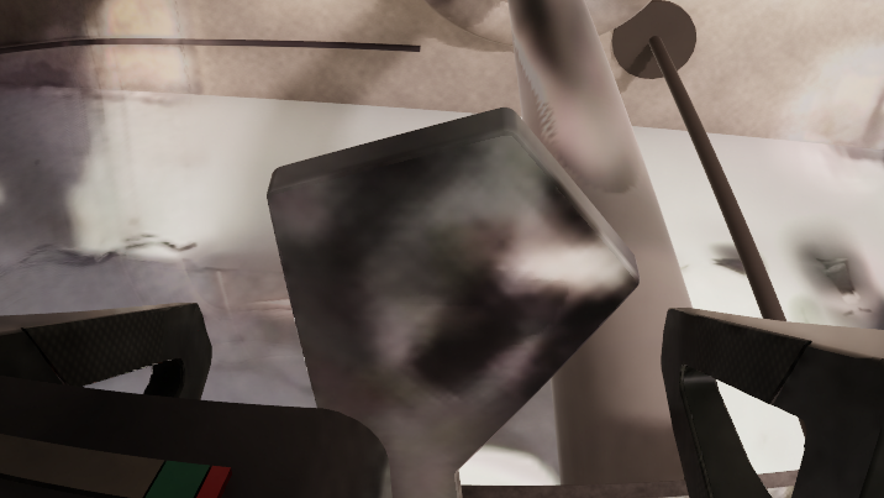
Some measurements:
**left/right + up/down from the gripper's centerline to the mottled grey bar at x=493, y=291**
1.3 cm to the right / 0.0 cm up.

**left/right + up/down from the gripper's centerline to the spot at pixel x=436, y=155**
0.1 cm to the right / 3.5 cm up.

**left/right + up/down from the gripper's centerline to the spot at pixel x=414, y=179**
0.3 cm to the left / 3.0 cm up.

**After a 1.1 cm push forward along its pointing axis, is the end effector still shy of the mottled grey bar at x=493, y=291? Answer yes or no.**
Yes.

